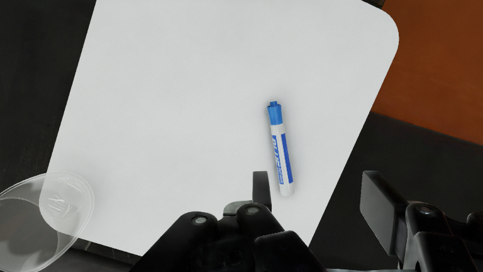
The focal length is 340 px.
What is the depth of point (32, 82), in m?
1.015
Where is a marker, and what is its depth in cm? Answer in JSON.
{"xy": [287, 181], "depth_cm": 42.2}
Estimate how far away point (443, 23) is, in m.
1.021
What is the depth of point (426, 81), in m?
1.053
